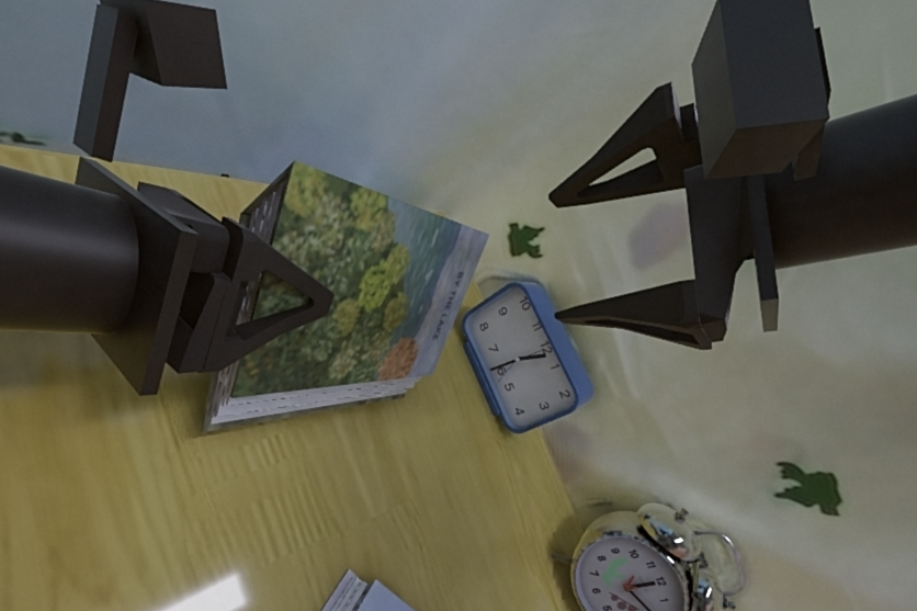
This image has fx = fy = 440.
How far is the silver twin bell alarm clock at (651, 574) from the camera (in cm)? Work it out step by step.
Physical size ≈ 15.2 cm
Edges: (574, 593), (739, 553)
Apparent size = √((739 − 574)² + (593 − 553)²) = 170 px
Distance from the camera = focal length × physical size / apparent size = 440 × 15.2 / 170 = 39.3 cm
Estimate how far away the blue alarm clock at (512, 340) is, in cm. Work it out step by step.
Physical size ≈ 14.4 cm
Edges: (490, 295), (552, 420)
Apparent size = √((552 − 490)² + (420 − 295)²) = 140 px
Distance from the camera = focal length × physical size / apparent size = 440 × 14.4 / 140 = 45.3 cm
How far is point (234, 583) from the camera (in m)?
0.260
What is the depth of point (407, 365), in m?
0.351
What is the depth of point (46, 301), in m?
0.149
